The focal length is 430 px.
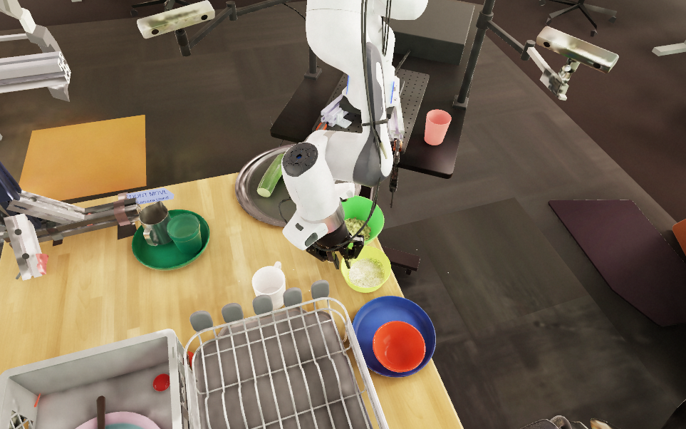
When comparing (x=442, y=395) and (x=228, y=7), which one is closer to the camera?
(x=442, y=395)

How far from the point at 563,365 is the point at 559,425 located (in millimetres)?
794

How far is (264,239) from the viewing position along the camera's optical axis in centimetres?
111.6

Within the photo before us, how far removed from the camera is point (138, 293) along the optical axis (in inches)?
39.57

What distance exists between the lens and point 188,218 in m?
1.063

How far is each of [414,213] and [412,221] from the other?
5.5 cm

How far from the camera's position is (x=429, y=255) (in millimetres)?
2024

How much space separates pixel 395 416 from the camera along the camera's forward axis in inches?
33.54

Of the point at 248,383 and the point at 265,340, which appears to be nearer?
the point at 248,383

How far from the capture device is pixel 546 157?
2.500m

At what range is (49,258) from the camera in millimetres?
1059

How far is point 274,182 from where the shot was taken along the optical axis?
120.7 cm

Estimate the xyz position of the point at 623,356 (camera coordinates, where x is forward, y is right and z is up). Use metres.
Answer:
(1.737, 1.139, -0.577)

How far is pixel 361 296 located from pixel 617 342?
4.498 feet

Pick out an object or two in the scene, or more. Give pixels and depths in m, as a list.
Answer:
- yellow bowl [379, 254]: 1.056 m
- red bowl [388, 343]: 0.938 m
- silver metal pitcher [154, 222]: 1.107 m
- dark green cup [182, 227]: 1.076 m
- dish rack [322, 291]: 0.904 m
- pink cup [438, 128]: 1.309 m

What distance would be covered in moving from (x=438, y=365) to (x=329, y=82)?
3.815ft

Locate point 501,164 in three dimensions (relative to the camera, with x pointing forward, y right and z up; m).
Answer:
(2.443, 0.901, 0.282)

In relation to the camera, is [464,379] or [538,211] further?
[538,211]
